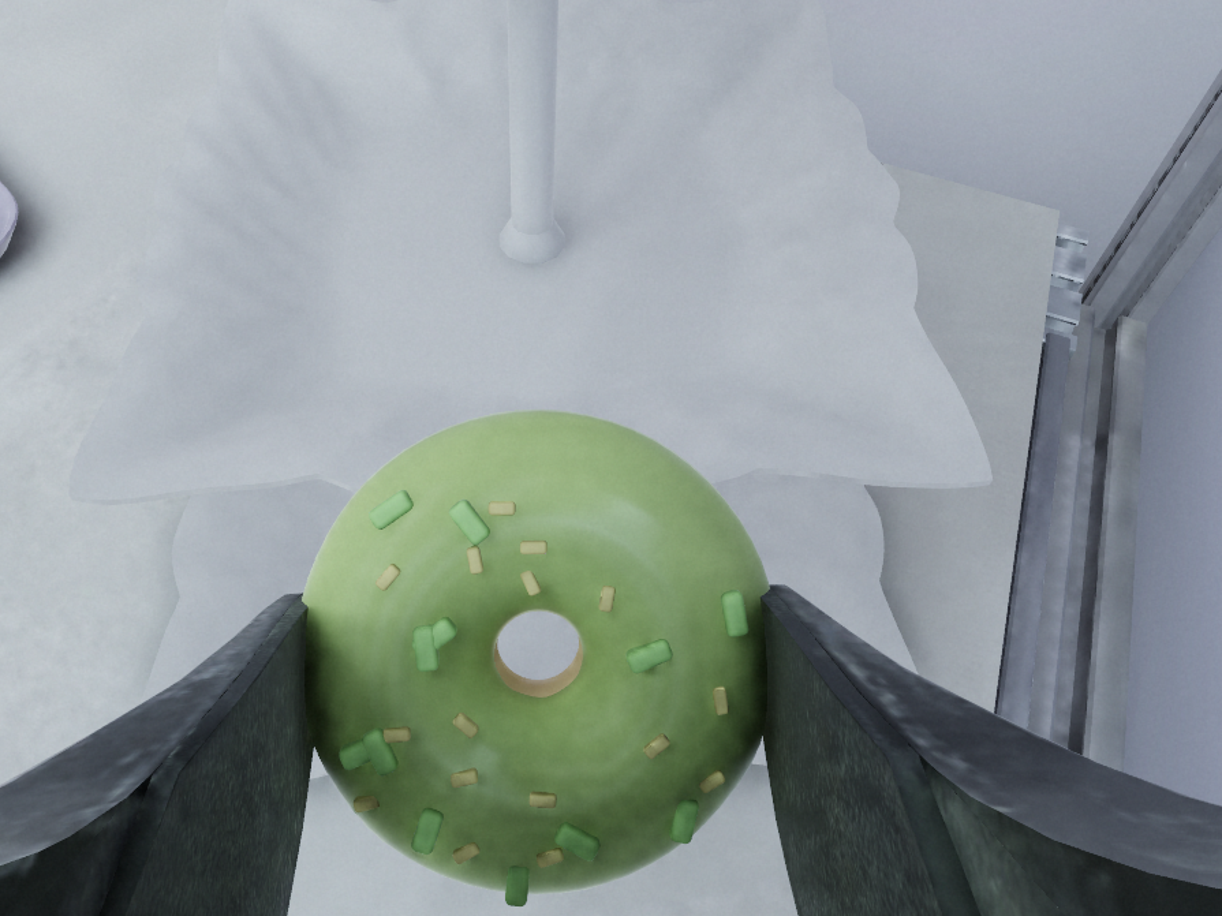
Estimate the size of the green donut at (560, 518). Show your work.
True span ≈ 6.6 cm
Edges: (535, 409), (535, 893)
Span in the image = 893 - 409 = 484 px
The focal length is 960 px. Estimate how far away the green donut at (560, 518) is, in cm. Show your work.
Depth = focal length × true span / span in the image = 960 × 6.6 / 484 = 13.1 cm
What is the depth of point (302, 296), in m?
0.26
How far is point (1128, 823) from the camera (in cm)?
6.4
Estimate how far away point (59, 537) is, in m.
0.35
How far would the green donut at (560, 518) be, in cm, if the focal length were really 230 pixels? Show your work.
Depth = focal length × true span / span in the image = 230 × 6.6 / 484 = 3.1 cm
